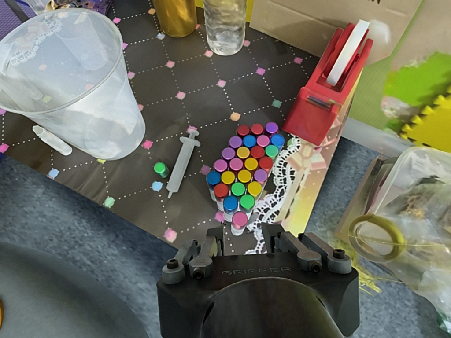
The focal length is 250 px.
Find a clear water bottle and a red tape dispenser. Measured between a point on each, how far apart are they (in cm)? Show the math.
Clear water bottle: pixel (232, 14), depth ~ 37.0 cm
Red tape dispenser: pixel (308, 115), depth ~ 33.5 cm
Offset in the image plane ~ 18.7 cm
Depth offset = 37.0 - 33.5 = 3.5 cm
Straight-line distance = sqrt(offset in the image plane**2 + depth offset**2) = sqrt(18.7**2 + 3.5**2) = 19.0 cm
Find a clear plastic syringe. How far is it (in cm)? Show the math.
Position in the image: (179, 175)
Edges: (176, 192), (193, 128)
Span in the image = sqrt((193 - 176)**2 + (192 - 128)**2) = 66 px
Actual span ~ 9.9 cm
Depth = focal length * actual span / span in the image = 250 * 9.9 / 66 = 37.5 cm
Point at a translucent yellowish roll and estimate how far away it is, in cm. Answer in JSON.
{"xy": [377, 260], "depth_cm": 38.8}
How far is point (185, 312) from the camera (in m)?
0.101
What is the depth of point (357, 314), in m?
0.111
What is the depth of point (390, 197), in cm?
53.6
